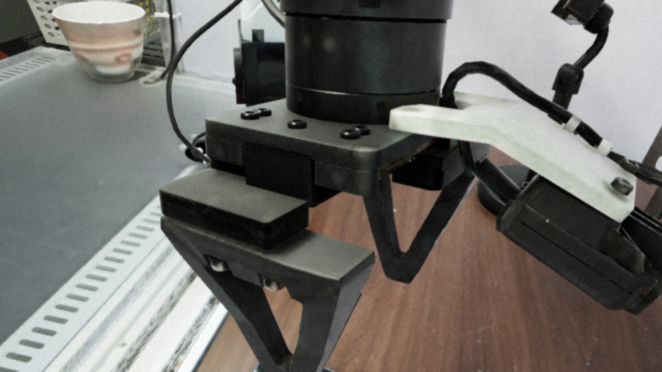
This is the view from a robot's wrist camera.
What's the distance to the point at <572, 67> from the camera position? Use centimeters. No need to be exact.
43
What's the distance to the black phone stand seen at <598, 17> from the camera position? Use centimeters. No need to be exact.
41
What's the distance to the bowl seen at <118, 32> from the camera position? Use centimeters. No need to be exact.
67
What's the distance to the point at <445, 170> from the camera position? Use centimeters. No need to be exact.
17
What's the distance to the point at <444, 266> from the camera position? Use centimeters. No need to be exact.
42
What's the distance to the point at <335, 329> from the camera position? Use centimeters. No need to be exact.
14
